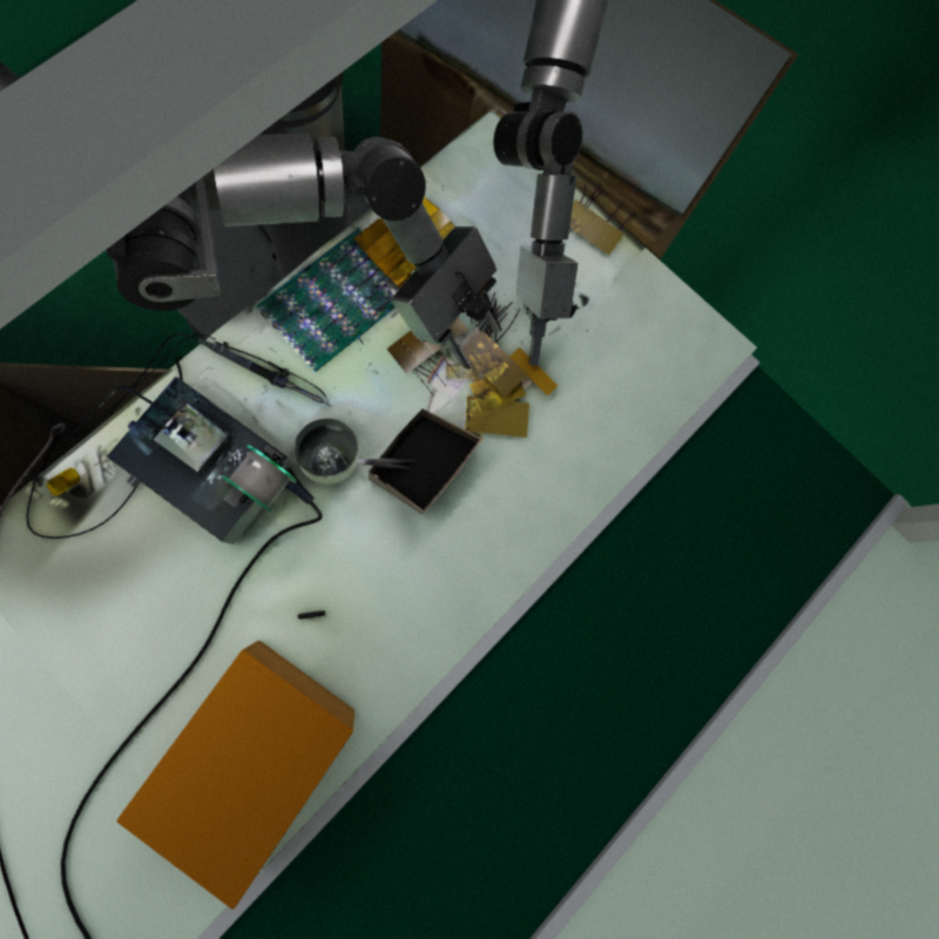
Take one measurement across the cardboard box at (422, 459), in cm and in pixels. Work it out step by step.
Physical size ≈ 13.5 cm
Endpoints: (393, 496), (452, 423)
Size in pixels = sqrt((452 - 393)^2 + (496 - 423)^2) = 94 px
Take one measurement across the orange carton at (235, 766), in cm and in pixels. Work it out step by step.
Physical size ≈ 16.7 cm
Endpoints: (183, 728), (298, 813)
Size in pixels = sqrt((298 - 183)^2 + (813 - 728)^2) = 143 px
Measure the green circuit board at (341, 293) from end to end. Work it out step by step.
Physical size ≈ 19.3 cm
Endpoints: (284, 340), (377, 265)
Size in pixels = sqrt((377 - 284)^2 + (340 - 265)^2) = 119 px
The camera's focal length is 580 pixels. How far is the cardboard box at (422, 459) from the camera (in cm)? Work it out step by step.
Distance from the camera = focal length * physical size / size in pixels = 580 * 13.5 / 94 = 83.3 cm
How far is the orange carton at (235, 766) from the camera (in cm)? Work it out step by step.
Distance from the camera = focal length * physical size / size in pixels = 580 * 16.7 / 143 = 67.7 cm
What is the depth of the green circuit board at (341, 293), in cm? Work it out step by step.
Distance from the camera = focal length * physical size / size in pixels = 580 * 19.3 / 119 = 94.1 cm
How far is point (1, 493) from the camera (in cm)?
114.3
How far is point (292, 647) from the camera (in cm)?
81.4
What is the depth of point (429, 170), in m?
0.966
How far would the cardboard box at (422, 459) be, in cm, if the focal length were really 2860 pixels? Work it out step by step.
Distance from the camera = focal length * physical size / size in pixels = 2860 * 13.5 / 94 = 410.7 cm
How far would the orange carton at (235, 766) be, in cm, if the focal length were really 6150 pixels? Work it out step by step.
Distance from the camera = focal length * physical size / size in pixels = 6150 * 16.7 / 143 = 718.2 cm
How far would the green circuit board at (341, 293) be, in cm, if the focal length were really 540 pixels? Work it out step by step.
Distance from the camera = focal length * physical size / size in pixels = 540 * 19.3 / 119 = 87.6 cm
